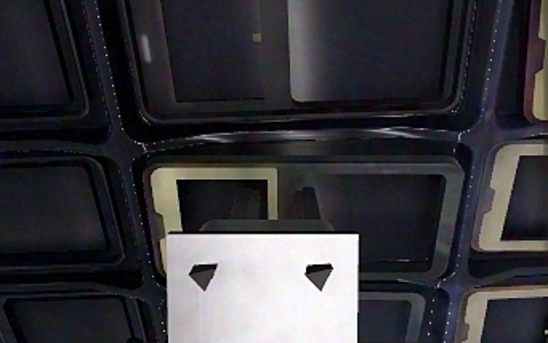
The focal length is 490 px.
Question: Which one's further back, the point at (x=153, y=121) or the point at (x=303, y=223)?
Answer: the point at (x=153, y=121)

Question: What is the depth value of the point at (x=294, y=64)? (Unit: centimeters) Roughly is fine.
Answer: 16 centimeters

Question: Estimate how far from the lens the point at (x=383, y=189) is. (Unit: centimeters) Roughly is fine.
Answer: 18 centimeters

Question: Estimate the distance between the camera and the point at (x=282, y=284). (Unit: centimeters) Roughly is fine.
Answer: 7 centimeters

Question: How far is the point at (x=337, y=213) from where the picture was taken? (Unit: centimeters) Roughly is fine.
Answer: 19 centimeters

